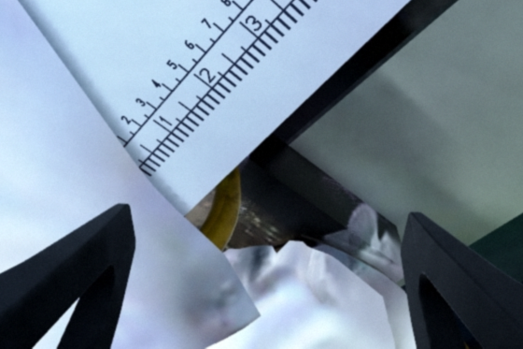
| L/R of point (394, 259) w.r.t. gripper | Right |
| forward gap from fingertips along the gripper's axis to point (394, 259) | 28 cm |
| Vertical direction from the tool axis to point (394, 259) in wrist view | Down |
